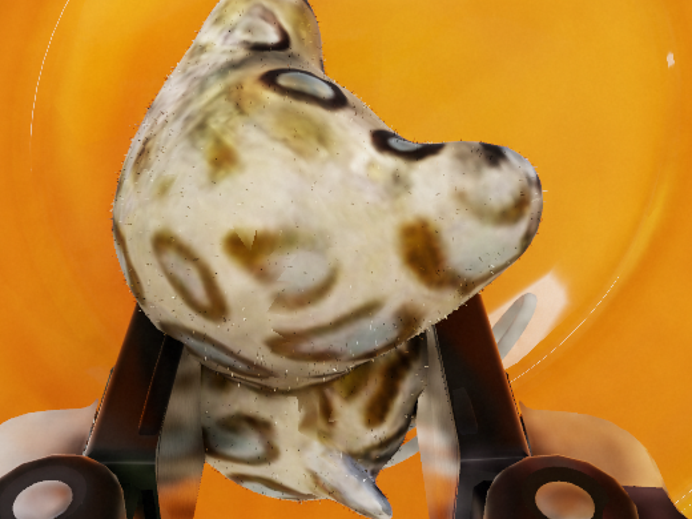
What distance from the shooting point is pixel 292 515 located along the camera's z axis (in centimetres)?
17.2

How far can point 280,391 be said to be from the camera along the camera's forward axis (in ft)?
0.318

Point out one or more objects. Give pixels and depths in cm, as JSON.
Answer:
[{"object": "leopard print toy", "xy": [290, 294], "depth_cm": 7.8}]

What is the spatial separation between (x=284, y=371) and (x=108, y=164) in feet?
0.267

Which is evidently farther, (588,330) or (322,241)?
(588,330)

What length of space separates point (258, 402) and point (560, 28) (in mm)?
99

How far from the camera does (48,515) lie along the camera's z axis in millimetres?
65

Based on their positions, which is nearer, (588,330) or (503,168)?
(503,168)

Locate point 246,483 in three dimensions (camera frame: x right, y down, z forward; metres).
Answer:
(-0.012, 0.028, 0.106)

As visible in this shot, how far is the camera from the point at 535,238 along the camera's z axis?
0.176m

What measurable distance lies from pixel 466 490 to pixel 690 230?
0.114 meters

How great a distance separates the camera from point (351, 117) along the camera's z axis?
84 mm

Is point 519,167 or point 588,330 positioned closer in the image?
point 519,167

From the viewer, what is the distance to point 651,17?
16.1 cm

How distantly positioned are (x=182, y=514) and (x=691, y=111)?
127 millimetres

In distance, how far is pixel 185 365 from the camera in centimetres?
9.1

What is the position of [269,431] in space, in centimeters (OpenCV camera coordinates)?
(-0.9, 2.0, 9.9)

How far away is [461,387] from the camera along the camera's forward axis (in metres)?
0.084
